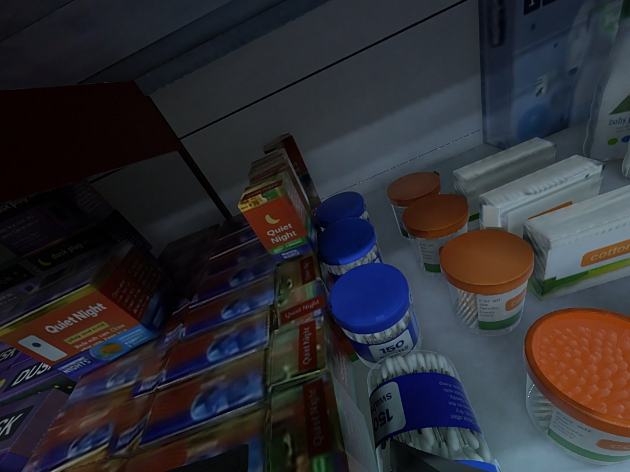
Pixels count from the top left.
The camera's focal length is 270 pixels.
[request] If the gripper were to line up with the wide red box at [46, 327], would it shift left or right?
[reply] left
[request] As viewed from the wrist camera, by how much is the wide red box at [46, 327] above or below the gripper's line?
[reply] up by 5.4 centimetres
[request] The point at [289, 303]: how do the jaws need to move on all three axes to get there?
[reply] left by 3.2 centimetres, up by 7.7 centimetres, forward by 9.6 centimetres
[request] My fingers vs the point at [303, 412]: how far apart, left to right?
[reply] left by 1.1 centimetres
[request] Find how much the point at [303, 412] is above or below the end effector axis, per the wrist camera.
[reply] up by 1.4 centimetres
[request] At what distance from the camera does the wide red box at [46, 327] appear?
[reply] 25.9 centimetres
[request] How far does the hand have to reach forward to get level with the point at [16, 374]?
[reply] 18.9 centimetres
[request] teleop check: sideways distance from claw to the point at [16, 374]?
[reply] left by 38.8 centimetres
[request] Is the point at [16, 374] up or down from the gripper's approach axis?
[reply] down
